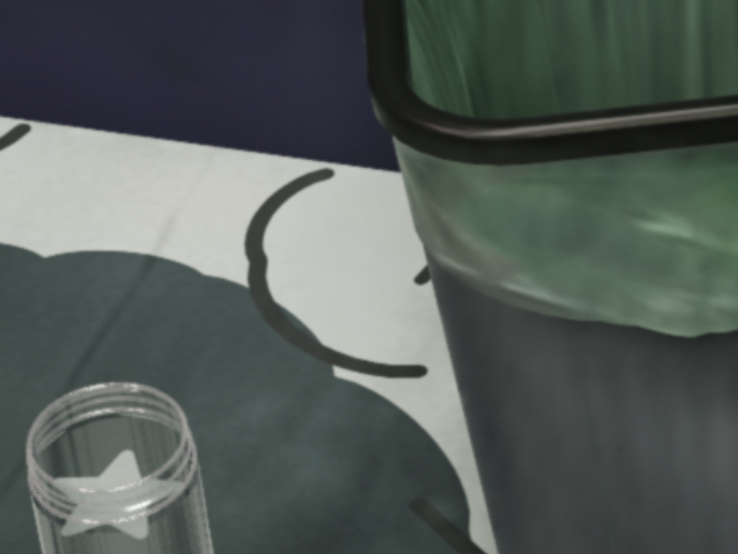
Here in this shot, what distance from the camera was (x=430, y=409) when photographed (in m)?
1.569

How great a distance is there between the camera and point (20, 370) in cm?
160.8

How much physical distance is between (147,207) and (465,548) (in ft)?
0.804

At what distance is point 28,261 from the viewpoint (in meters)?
1.659

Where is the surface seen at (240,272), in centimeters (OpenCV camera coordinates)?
(-5.1, -0.2, 164.2)

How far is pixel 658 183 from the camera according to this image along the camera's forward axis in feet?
4.113

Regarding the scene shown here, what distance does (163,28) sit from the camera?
66.47 inches

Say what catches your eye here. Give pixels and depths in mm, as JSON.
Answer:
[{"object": "empty tall clear jar", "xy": [140, 484], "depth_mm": 1409}]

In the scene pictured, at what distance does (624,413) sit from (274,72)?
1.315 feet

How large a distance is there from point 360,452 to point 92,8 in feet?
0.811

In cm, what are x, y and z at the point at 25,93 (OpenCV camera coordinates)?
(-14.3, -7.7, 173.3)

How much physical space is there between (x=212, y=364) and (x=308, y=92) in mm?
144

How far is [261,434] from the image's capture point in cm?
156.7

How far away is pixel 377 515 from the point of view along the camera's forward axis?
1527 mm

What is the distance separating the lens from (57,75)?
5.646 feet
